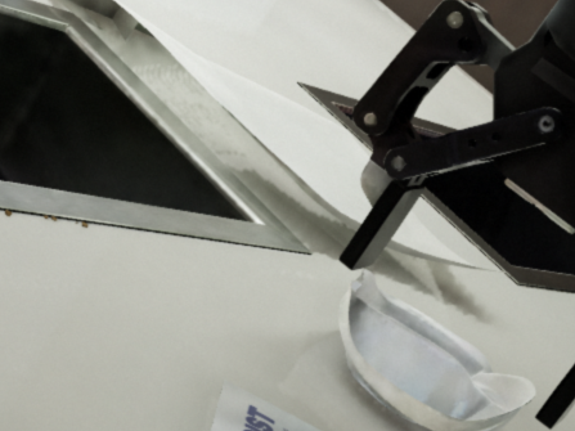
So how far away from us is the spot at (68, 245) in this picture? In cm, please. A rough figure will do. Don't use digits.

forty-eight centimetres

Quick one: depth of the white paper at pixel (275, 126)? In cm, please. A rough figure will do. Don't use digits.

seventy-two centimetres

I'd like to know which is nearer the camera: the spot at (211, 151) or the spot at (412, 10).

the spot at (211, 151)

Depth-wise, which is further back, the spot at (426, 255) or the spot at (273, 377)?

the spot at (426, 255)

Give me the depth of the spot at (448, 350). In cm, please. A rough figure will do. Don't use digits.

fifty-eight centimetres

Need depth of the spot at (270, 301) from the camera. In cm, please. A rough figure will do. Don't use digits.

fifty-three centimetres

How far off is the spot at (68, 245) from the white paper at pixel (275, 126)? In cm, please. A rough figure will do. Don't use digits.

twenty-six centimetres

